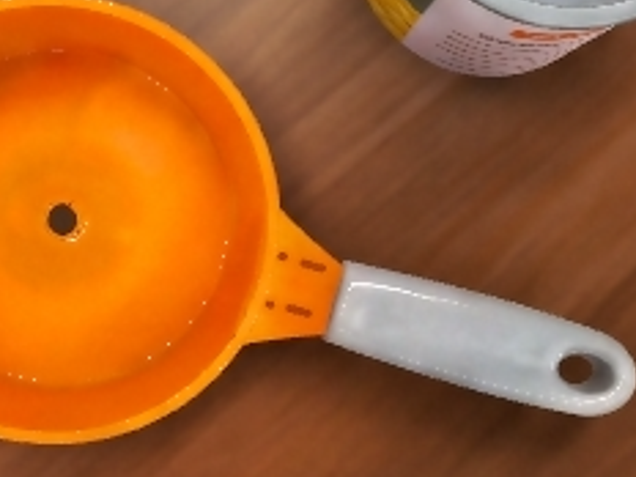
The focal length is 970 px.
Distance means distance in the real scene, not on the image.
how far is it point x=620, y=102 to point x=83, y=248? 12.7 cm
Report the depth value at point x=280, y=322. 20.0 cm
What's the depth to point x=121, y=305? 21.8 cm
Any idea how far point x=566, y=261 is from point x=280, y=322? 7.2 cm
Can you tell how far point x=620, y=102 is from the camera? 22.9 cm
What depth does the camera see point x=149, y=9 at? 22.2 cm
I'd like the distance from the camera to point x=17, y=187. 21.3 cm
